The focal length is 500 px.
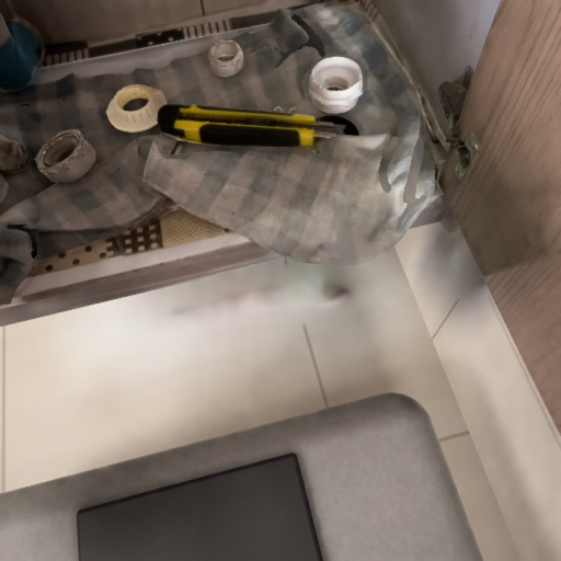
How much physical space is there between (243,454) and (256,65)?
15.02 inches

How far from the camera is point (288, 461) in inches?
17.52

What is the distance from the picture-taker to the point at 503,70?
1.020 ft

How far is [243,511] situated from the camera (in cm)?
42.9

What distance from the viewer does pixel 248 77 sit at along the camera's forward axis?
1.656 feet

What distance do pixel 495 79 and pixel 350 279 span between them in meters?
0.448

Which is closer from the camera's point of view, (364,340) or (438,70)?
(438,70)

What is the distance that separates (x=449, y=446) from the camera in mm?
639

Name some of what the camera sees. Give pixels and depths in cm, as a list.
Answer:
- cream flanged lock nut (148, 116): 47.9 cm
- coupling nut (68, 167): 43.5 cm
- white pipe fitting (338, 72): 47.8 cm
- small white ring nut (222, 49): 51.5 cm

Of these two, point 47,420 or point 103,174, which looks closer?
point 103,174

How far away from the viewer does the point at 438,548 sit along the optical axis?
1.365ft

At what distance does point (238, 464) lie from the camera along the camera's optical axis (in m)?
0.454

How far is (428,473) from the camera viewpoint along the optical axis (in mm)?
443

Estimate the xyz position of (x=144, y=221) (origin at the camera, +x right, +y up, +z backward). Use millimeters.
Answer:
(-120, 52, -441)

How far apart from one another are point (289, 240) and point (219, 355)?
0.317 meters

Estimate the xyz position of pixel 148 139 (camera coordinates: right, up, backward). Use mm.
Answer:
(-121, 129, -460)

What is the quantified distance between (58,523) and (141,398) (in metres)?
0.253

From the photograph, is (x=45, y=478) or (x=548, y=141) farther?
(x=45, y=478)
